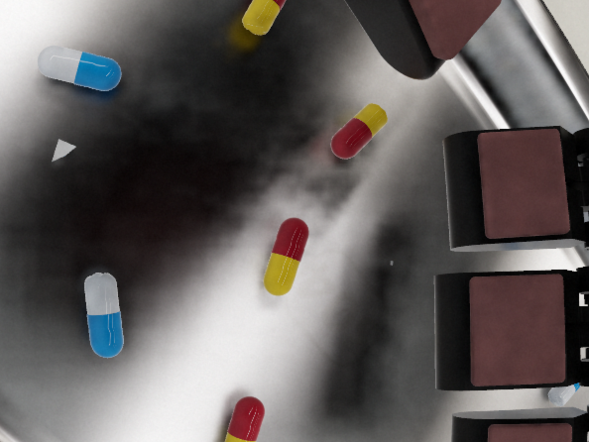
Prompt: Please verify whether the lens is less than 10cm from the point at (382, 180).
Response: no

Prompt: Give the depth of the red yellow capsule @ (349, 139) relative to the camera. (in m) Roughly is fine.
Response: 0.15m

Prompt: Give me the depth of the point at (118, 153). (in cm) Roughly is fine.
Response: 13cm

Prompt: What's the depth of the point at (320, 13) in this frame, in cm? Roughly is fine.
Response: 15cm

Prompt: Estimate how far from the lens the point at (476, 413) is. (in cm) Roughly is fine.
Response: 12cm

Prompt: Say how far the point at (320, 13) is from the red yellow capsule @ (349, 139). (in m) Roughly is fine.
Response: 0.04m

